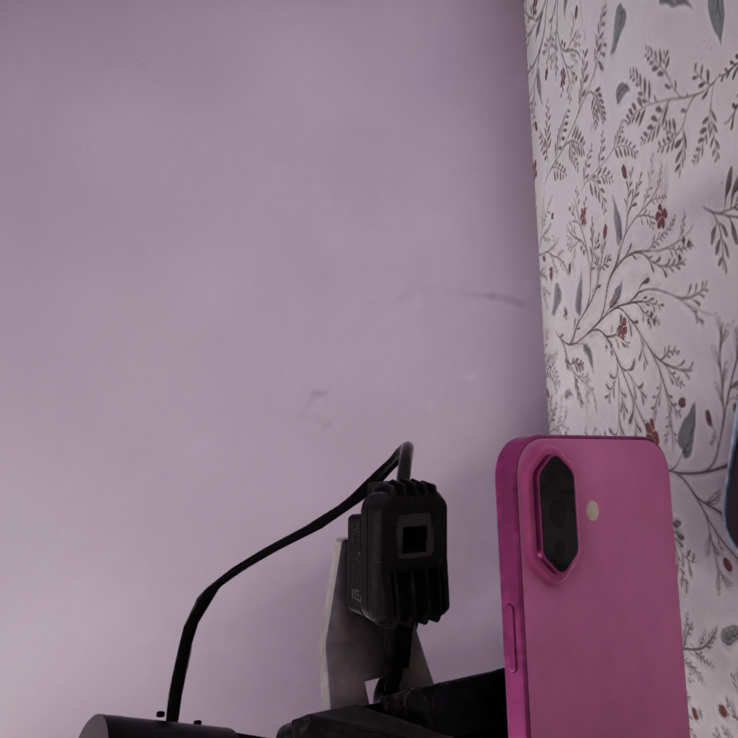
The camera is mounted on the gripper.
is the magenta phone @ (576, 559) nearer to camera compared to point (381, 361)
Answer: yes
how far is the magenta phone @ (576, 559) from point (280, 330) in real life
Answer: They're about 57.6 cm apart.
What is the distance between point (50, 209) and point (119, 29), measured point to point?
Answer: About 18.3 cm apart.
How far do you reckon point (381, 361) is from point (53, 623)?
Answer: 39.2 cm
